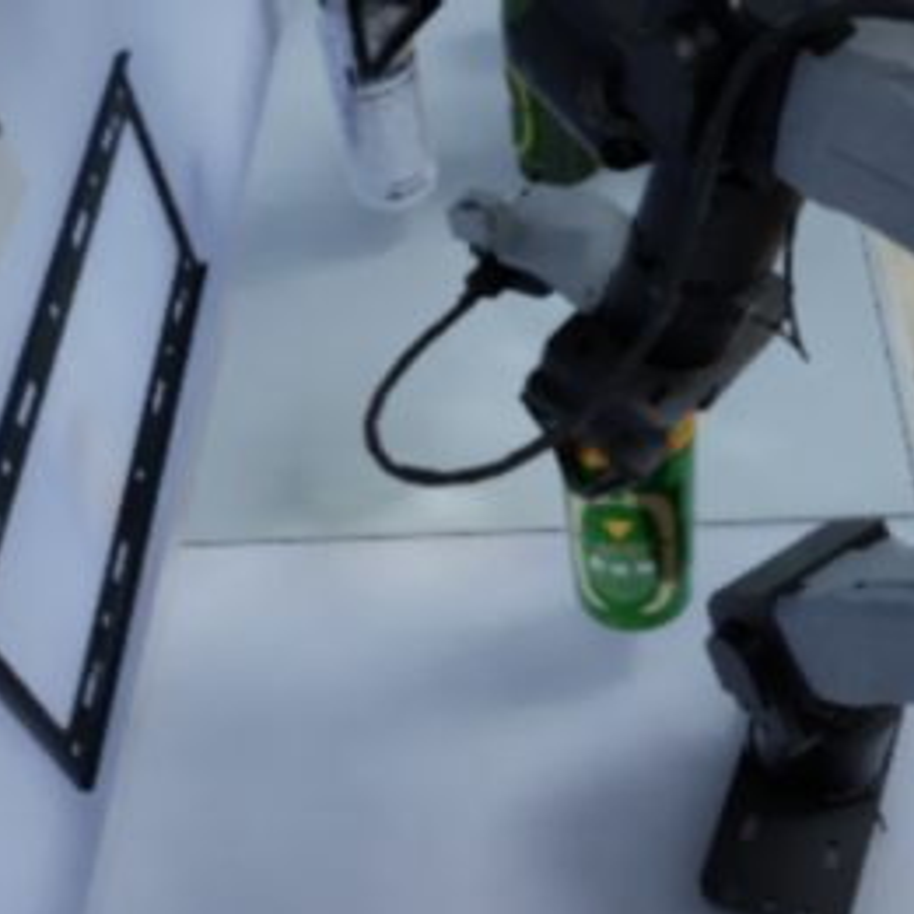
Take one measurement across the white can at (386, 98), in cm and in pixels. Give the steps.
True size ≈ 6.6 cm
Edge pixels: (332, 111), (423, 90)
Size in the image = √((423 − 332)² + (111 − 90)²) = 93 px
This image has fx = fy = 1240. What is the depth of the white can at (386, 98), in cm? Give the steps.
Distance from the camera = focal length × true size ÷ size in the image = 1240 × 6.6 ÷ 93 = 88.0 cm
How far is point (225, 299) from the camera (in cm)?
100.8
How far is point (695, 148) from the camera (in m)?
0.40
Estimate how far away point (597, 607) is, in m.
0.68
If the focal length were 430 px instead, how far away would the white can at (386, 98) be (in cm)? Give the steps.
Distance from the camera = focal length × true size ÷ size in the image = 430 × 6.6 ÷ 93 = 30.5 cm
